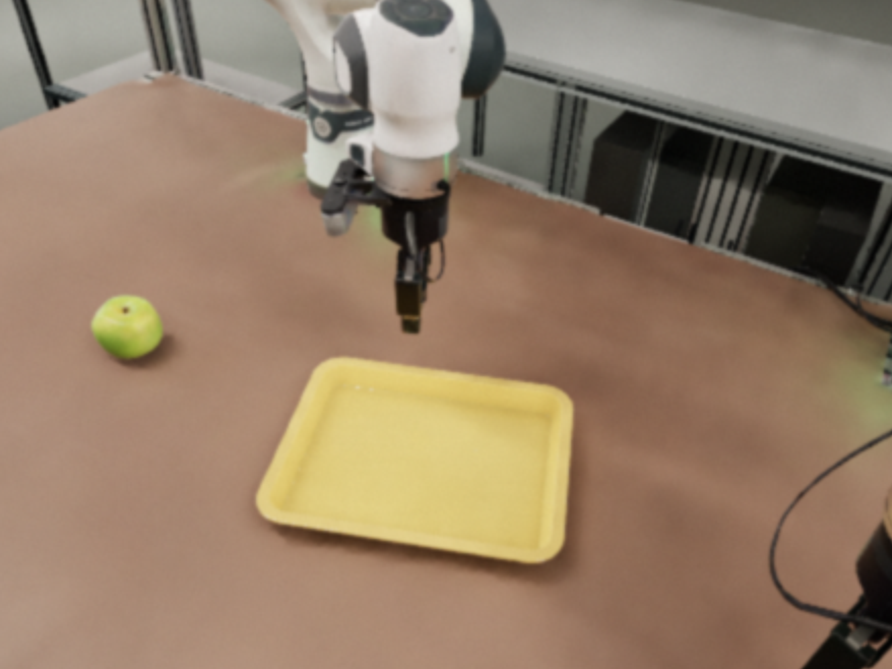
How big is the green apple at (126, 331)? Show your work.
Actual size ≈ 8.2 cm
Opposite edges: (126, 296), (126, 357)
Size in the image = 357 − 296 = 61 px
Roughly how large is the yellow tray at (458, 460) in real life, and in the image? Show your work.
Actual size ≈ 33.5 cm
Opposite edges: (284, 434), (568, 479)
Size in the image = √((568 − 284)² + (479 − 434)²) = 288 px
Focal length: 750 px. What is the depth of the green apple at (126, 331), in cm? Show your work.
Depth = focal length × actual size / size in the image = 750 × 8.2 / 61 = 100.8 cm
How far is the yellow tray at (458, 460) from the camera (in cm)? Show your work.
Depth = focal length × actual size / size in the image = 750 × 33.5 / 288 = 87.2 cm
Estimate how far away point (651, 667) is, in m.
0.73
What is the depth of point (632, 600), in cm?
78.0
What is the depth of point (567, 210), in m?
1.38
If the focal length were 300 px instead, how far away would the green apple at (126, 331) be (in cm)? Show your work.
Depth = focal length × actual size / size in the image = 300 × 8.2 / 61 = 40.3 cm
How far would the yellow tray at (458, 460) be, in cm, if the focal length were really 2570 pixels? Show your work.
Depth = focal length × actual size / size in the image = 2570 × 33.5 / 288 = 298.9 cm
